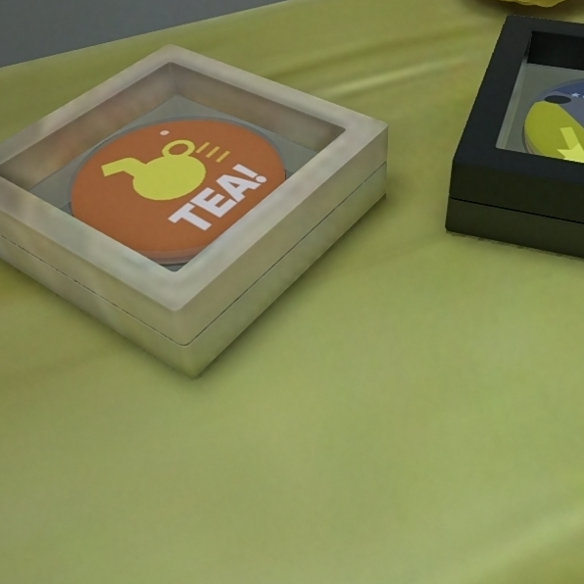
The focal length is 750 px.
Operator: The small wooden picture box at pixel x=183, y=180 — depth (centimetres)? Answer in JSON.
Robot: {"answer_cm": 16.1}
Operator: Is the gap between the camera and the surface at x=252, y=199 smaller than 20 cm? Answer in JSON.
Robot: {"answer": true}
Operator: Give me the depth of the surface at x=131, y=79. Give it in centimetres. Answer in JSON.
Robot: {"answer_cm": 17.9}
